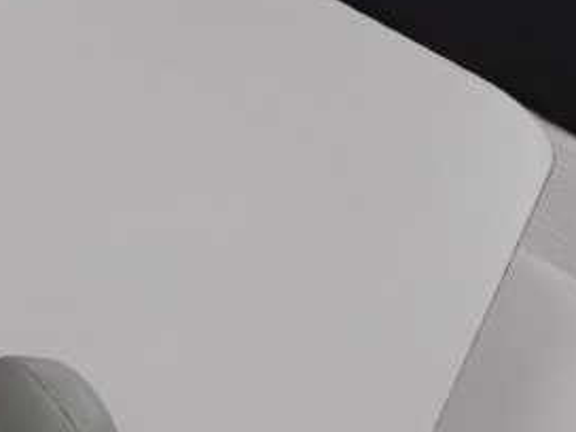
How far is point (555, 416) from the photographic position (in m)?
1.148

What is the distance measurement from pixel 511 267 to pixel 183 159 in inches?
6.85

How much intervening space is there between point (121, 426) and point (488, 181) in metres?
0.251

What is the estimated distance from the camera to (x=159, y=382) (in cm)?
99.2

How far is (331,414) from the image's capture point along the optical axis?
1.017 meters

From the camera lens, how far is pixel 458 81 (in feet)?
4.001

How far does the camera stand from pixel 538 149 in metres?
1.204

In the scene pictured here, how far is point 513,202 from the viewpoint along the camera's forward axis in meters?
1.166

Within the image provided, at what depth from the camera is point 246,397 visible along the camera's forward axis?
1005mm

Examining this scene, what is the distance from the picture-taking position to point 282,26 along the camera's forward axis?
119.7cm

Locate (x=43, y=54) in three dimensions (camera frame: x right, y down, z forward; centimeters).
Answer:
(-8.6, -5.7, 111.4)

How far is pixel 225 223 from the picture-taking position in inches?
42.41

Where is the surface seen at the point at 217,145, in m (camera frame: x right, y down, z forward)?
(-0.025, -0.025, 1.114)

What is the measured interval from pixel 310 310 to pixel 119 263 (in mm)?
69

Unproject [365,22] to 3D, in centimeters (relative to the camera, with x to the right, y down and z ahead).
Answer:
(3.0, -7.5, 122.6)
